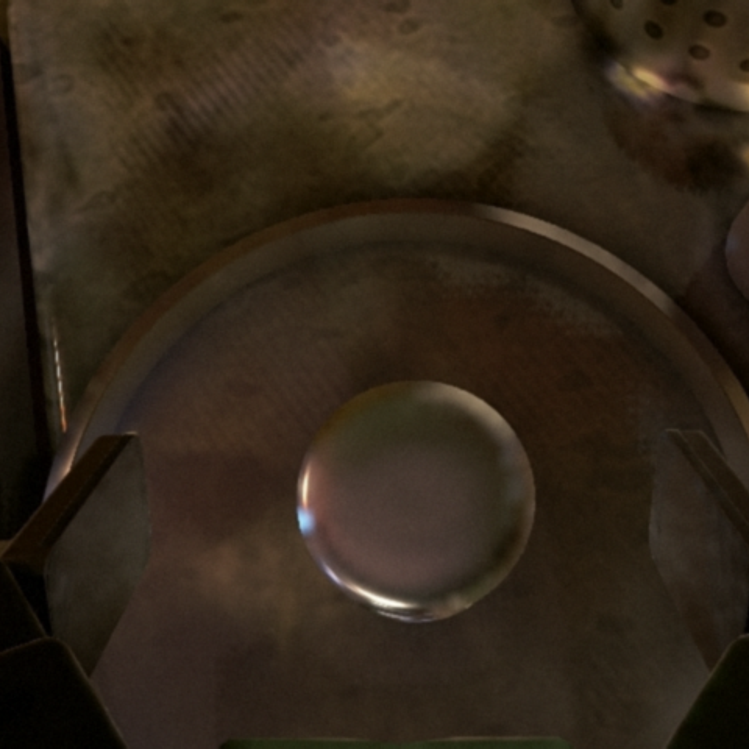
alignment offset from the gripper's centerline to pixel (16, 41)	Left by 12.2 cm and up by 6.9 cm.
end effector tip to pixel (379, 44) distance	17.4 cm.
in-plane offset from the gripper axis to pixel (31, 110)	Left by 11.3 cm and up by 4.9 cm.
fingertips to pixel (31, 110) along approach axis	14.6 cm.
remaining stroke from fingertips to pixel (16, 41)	16.3 cm.
